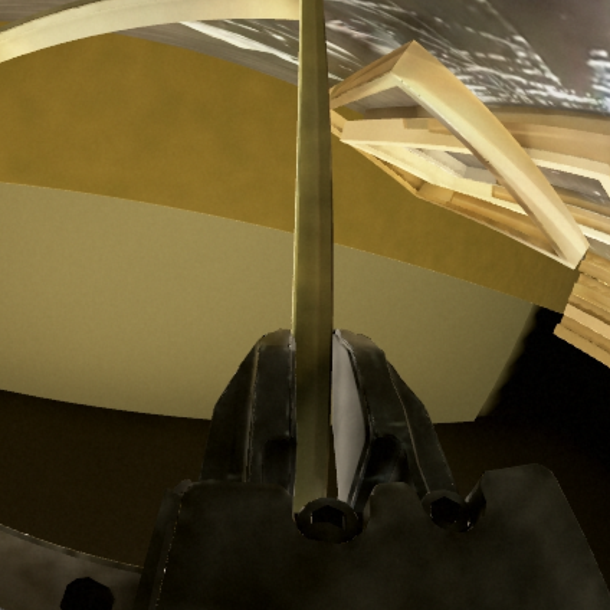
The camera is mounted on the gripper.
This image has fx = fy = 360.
the depth at point (525, 108) in cm?
About 21.5 centimeters from the camera.
does point (43, 19) exceed 6 centimeters in distance from the camera
Return a boolean.
true
How far apart, point to point, are point (43, 19) and point (325, 356) in cm?
Straight line: 23.0 centimeters.
Estimate the true distance between point (315, 158) and point (525, 108). (Unit: cm)
Around 22.7 centimeters.
Please verify whether the lens is less than 1.6 centimeters from point (498, 492). Return a boolean.
false
How far does the camera sit from point (315, 158) in cm?
Its depth is about 10.4 centimeters.
Depth of point (574, 163) from the viewer in cm?
It's roughly 16.5 centimeters from the lens.
